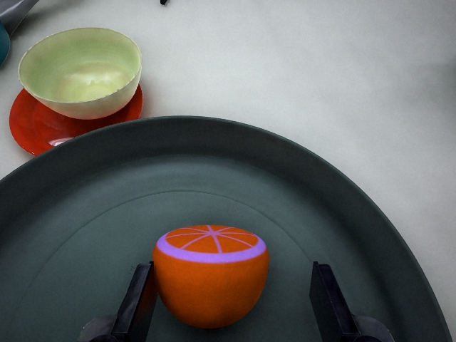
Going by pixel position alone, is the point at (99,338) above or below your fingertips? below
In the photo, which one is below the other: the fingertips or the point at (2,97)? the fingertips
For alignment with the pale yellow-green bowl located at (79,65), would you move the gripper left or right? left
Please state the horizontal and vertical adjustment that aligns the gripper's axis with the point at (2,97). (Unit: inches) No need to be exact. left: 7 in / up: 2 in
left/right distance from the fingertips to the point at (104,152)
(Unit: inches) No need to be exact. left: 3 in
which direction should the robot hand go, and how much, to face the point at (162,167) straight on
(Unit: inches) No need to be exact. left: 2 in / up: 1 in
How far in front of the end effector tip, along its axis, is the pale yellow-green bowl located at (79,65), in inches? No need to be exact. roughly 5 in
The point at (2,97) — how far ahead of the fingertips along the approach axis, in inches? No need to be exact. roughly 5 in
